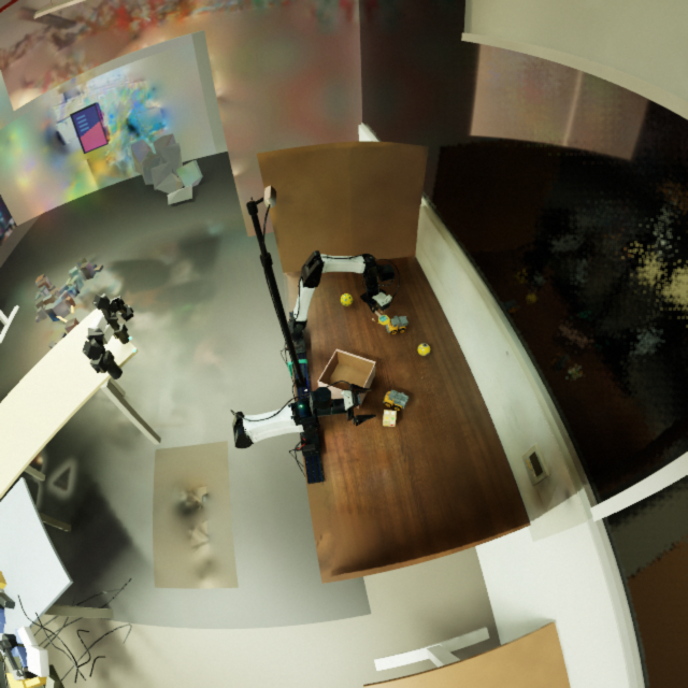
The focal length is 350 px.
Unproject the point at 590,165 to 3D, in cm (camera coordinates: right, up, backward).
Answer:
(60.6, 44.0, -63.2)

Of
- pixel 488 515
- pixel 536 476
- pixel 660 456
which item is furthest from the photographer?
pixel 488 515

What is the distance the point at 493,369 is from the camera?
1.319 m

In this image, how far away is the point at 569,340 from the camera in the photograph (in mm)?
877

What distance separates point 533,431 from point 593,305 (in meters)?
0.508

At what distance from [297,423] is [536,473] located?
863mm

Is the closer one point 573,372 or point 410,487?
point 573,372

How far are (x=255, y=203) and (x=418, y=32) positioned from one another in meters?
1.422

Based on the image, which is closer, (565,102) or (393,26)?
(565,102)

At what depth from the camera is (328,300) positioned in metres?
1.871

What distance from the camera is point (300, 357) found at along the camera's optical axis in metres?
1.615

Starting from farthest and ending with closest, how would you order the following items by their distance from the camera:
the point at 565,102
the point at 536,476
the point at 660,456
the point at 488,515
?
the point at 488,515 > the point at 536,476 > the point at 565,102 > the point at 660,456

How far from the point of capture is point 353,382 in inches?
60.52

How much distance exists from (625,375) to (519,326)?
50.7 centimetres

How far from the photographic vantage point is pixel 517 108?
82.9cm

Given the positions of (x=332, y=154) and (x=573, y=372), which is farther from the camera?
(x=332, y=154)

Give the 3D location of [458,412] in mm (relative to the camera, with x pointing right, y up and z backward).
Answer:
(487, -291, -1418)

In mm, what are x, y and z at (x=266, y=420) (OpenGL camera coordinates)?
(-270, -266, -1172)

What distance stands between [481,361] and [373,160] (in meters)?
1.084

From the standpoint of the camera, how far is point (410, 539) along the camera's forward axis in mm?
1105

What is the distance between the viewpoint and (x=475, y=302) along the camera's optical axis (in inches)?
54.92

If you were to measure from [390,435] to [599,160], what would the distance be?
1.194 meters

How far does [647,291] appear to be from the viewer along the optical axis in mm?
557
